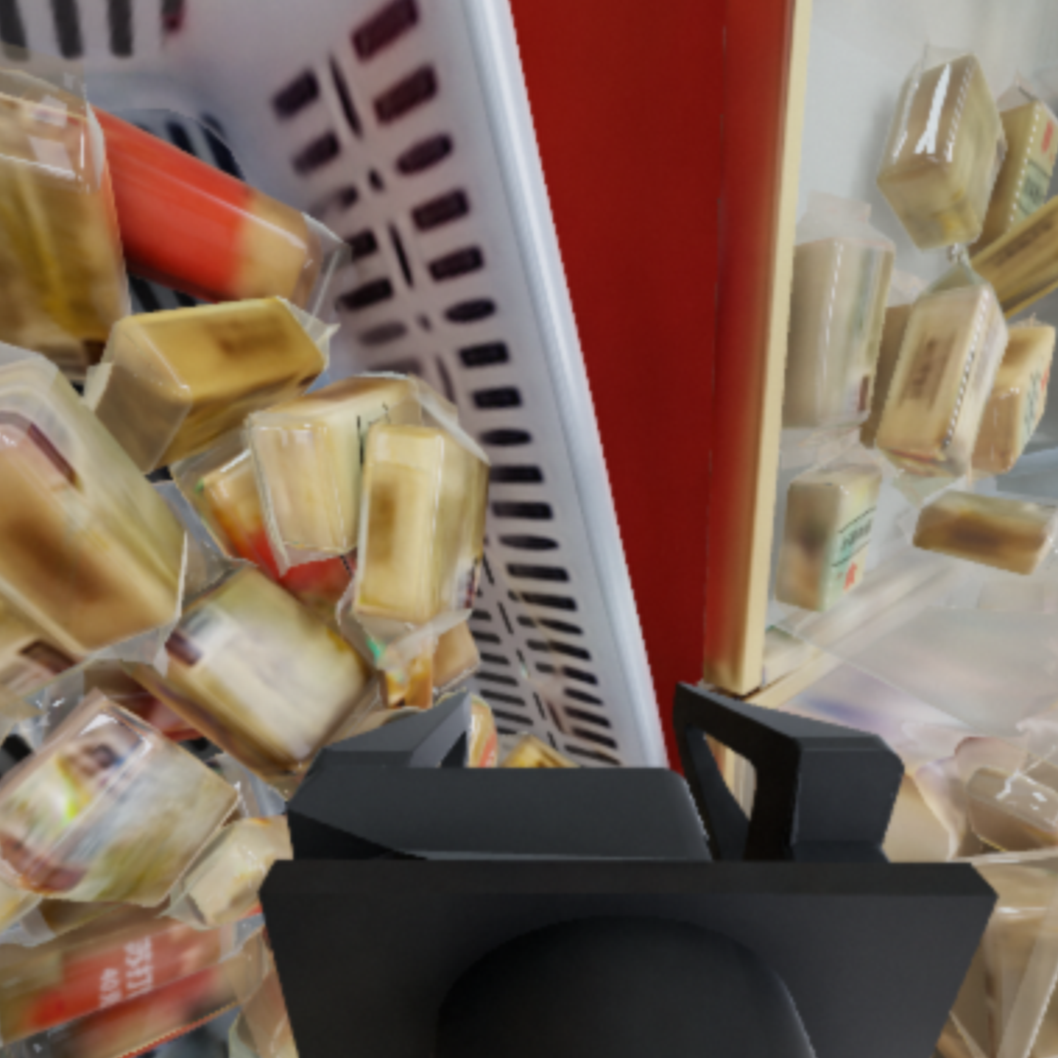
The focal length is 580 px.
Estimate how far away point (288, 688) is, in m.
0.21
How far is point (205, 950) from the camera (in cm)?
24.4
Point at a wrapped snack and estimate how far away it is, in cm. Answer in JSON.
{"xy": [414, 484], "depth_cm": 19.5}
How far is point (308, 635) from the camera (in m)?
0.22
